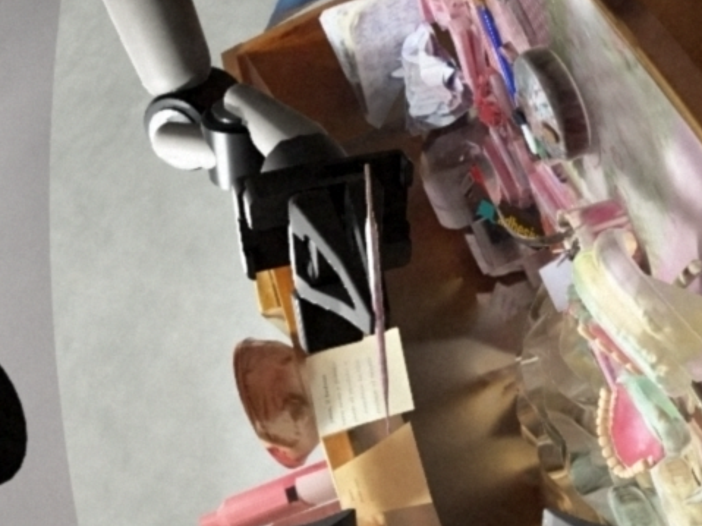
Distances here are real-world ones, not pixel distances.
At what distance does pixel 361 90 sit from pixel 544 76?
0.379m

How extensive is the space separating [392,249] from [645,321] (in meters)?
0.171

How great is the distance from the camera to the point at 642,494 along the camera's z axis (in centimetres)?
47.2

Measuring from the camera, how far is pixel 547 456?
571 mm

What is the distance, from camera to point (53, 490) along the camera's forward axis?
2.666 ft

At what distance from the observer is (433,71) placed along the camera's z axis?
2.236 feet

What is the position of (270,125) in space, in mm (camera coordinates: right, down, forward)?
(-51, -87, 410)

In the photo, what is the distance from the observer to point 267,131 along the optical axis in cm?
41.0

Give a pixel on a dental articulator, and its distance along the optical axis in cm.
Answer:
[648, 343], 25.4 cm

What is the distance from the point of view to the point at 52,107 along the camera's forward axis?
1.202 m

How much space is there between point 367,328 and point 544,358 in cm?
30.8

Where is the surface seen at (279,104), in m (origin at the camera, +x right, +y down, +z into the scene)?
(-0.047, -0.102, 0.419)

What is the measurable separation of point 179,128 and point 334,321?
0.172 metres

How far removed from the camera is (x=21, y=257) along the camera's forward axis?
1037 millimetres

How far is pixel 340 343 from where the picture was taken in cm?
44.0
